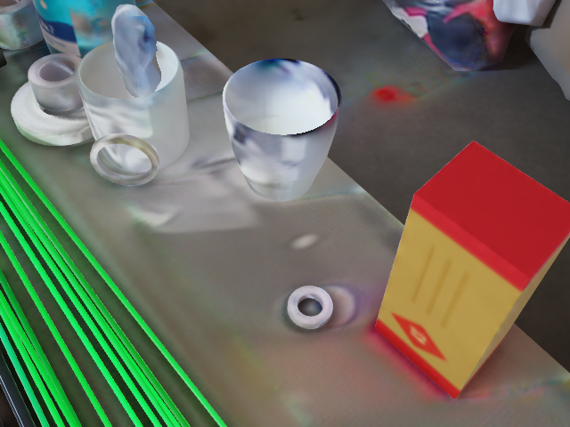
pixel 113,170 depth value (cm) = 58.0
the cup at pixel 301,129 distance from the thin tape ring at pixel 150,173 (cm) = 14.6
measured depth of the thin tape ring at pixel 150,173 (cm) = 55.4
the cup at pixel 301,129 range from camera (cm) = 57.7
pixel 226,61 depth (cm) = 199.2
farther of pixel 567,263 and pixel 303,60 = pixel 303,60
